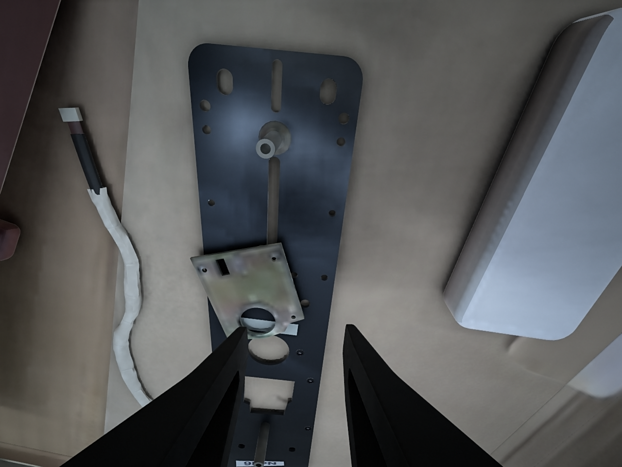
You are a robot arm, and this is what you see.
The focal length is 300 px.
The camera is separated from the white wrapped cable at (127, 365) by 20.1 cm.
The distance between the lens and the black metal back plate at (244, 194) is 14.7 cm.
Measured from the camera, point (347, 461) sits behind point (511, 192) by 12.5 cm.
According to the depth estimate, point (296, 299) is 16.8 cm from the camera.
